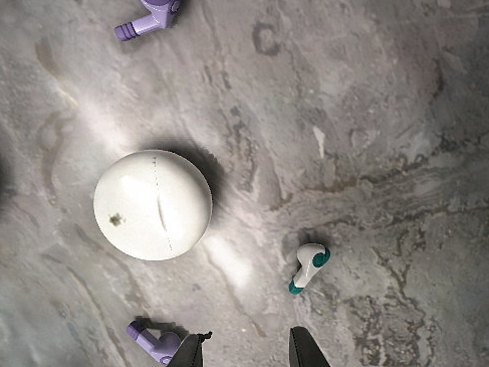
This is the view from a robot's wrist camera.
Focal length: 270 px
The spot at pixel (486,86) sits 14.7 cm from the gripper's fingertips.
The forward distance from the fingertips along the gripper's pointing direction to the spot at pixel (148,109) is 6.3 cm.
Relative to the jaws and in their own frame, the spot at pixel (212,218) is 1.8 cm left, 1.3 cm up and 5.8 cm forward.
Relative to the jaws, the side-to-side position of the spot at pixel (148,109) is 4.4 cm left.
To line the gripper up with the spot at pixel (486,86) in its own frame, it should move 11.1 cm right and 7.5 cm up.
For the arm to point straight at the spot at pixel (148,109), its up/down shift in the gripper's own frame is 6.6 cm up.
